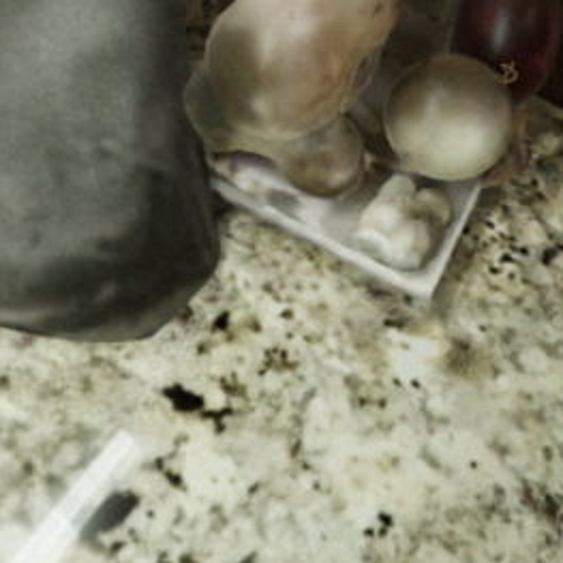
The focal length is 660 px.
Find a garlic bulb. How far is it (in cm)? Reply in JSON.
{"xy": [409, 232], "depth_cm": 38.3}
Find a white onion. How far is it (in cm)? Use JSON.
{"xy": [444, 138], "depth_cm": 39.9}
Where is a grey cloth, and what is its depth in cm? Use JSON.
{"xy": [73, 28], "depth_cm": 36.0}
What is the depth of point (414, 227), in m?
0.38
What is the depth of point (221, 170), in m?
0.44
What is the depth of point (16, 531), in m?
0.30
